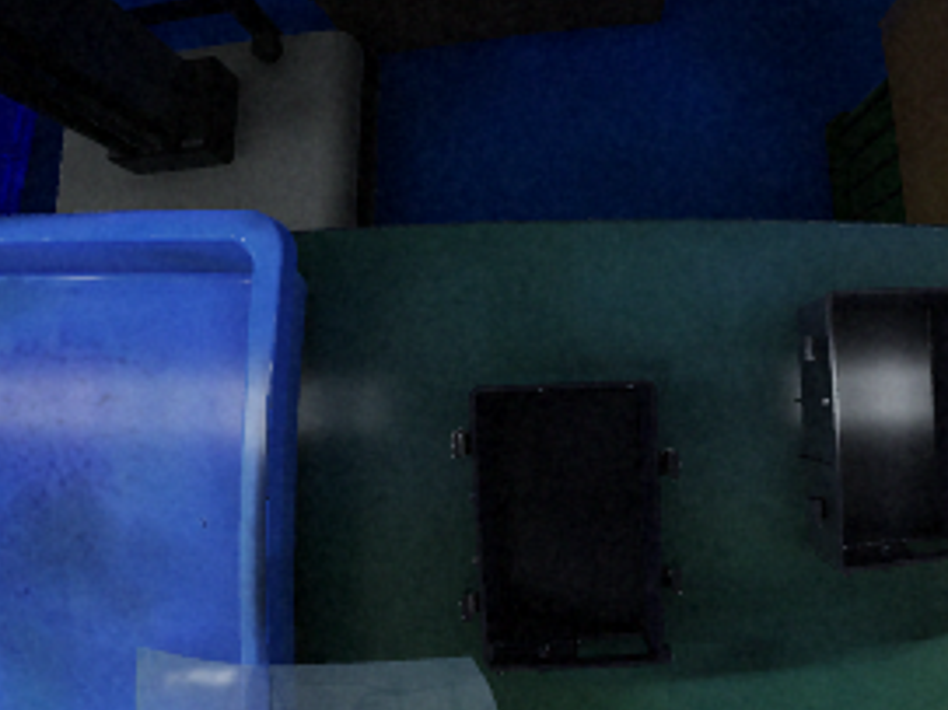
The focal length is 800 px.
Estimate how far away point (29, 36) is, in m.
0.545
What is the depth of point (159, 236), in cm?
31.5
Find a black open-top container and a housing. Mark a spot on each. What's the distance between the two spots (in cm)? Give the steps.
Black open-top container: pixel (582, 445), depth ≈ 38.4 cm
Housing: pixel (865, 396), depth ≈ 38.4 cm
Offset in the image plane ≈ 14.5 cm
Depth offset = 38.4 - 38.4 = 0.0 cm
Straight-line distance = sqrt(offset in the image plane^2 + depth offset^2) = sqrt(14.5^2 + 0.0^2) = 14.5 cm
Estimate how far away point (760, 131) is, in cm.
115.1
